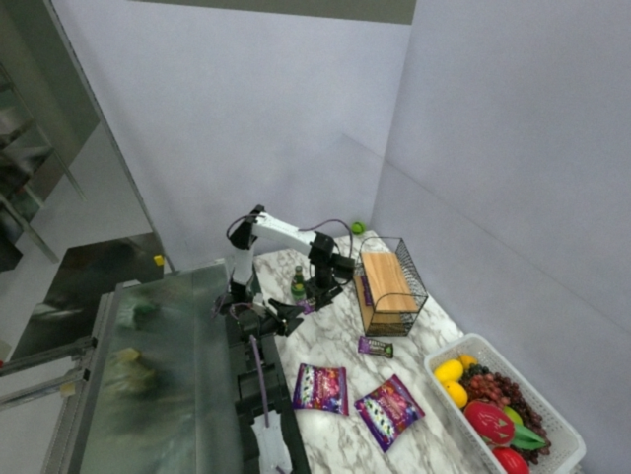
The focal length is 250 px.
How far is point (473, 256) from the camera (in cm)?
87.7
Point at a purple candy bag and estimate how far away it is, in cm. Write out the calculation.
Pixel: (388, 409)
Opposite edges: (368, 428), (412, 397)
Size in pixels = sqrt((412 - 368)**2 + (428 - 397)**2) = 54 px
Actual size ~ 16.6 cm
Depth = focal length * actual size / size in pixels = 250 * 16.6 / 54 = 76.9 cm
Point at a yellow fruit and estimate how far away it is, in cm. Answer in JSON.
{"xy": [457, 392], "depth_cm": 72.3}
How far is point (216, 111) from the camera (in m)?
0.843
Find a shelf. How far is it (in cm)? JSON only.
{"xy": [387, 296], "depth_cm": 88.7}
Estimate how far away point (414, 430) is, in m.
0.731
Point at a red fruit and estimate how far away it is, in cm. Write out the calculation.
Pixel: (481, 415)
Opposite edges: (492, 445), (510, 419)
Size in pixels = sqrt((510 - 492)**2 + (445 - 419)**2) = 32 px
Actual size ~ 8.1 cm
Depth = focal length * actual size / size in pixels = 250 * 8.1 / 32 = 63.3 cm
